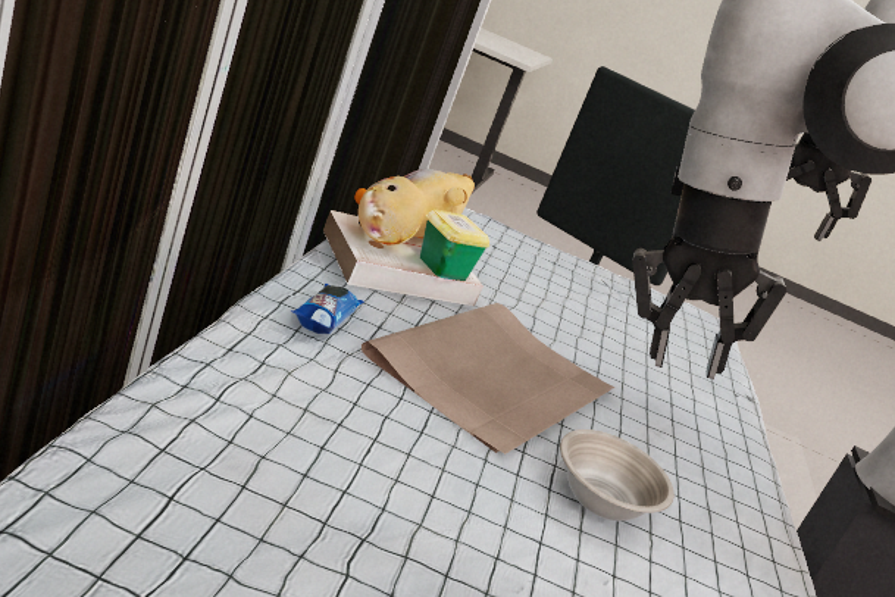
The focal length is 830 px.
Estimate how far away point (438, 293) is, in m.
1.200
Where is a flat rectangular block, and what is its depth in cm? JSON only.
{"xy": [382, 274], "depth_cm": 114.9}
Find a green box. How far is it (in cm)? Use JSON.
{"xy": [459, 261], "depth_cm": 117.8}
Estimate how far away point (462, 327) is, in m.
1.115
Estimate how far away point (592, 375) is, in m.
1.167
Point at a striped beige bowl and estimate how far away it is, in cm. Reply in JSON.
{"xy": [631, 487], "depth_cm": 93.2}
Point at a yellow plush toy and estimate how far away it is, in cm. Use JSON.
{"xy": [396, 197], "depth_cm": 116.4}
